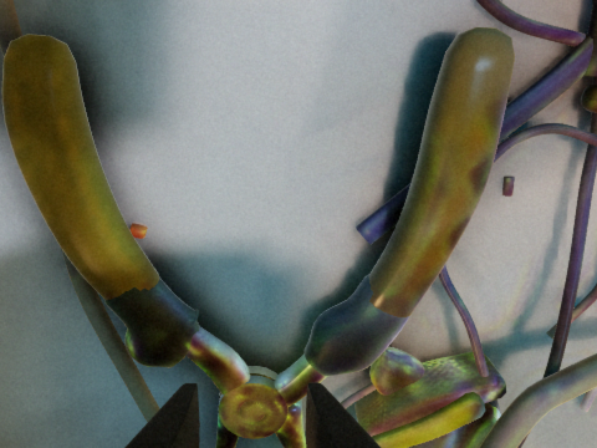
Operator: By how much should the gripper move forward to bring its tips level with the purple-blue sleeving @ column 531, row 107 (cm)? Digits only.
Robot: 4
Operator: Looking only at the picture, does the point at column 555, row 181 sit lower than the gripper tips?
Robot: No.
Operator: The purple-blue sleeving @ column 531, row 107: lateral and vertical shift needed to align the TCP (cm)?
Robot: right by 7 and up by 6
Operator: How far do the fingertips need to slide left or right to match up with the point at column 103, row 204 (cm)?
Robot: left by 4
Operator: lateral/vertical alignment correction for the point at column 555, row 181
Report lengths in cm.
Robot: right by 8 and up by 4
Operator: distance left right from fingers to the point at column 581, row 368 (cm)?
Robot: right by 9
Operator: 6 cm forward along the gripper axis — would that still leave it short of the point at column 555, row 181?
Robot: No.
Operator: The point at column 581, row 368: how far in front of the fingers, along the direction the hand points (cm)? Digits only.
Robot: 2
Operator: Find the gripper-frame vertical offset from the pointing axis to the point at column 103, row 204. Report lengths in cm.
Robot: up by 4
